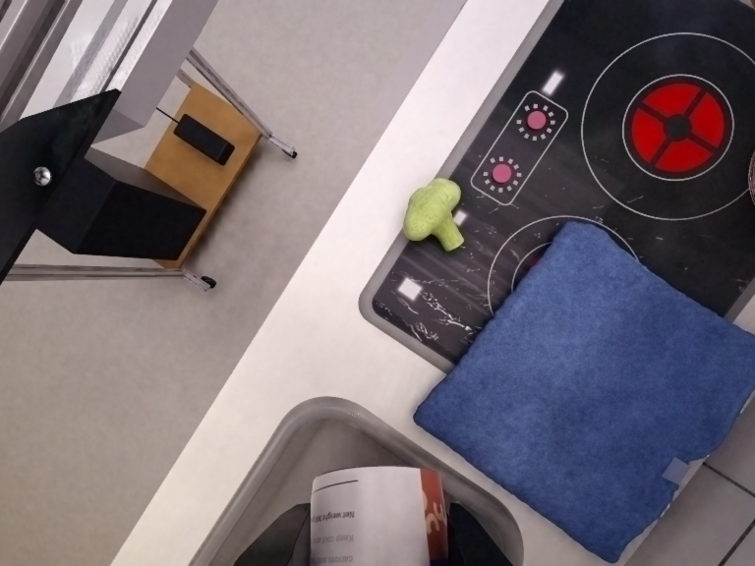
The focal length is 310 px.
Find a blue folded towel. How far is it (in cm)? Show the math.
Position in the image: (569, 397)
Edge pixels: (516, 496), (672, 287)
Size in pixels = √((672 - 516)² + (496 - 287)²) = 261 px
Actual size ≈ 14.8 cm
Distance from the camera = focal length · actual size / size in pixels = 310 · 14.8 / 261 = 17.6 cm
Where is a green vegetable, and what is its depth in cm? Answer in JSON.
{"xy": [435, 214], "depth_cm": 16.3}
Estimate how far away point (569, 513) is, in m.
0.18
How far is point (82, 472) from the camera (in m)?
0.96
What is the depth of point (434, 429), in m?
0.18
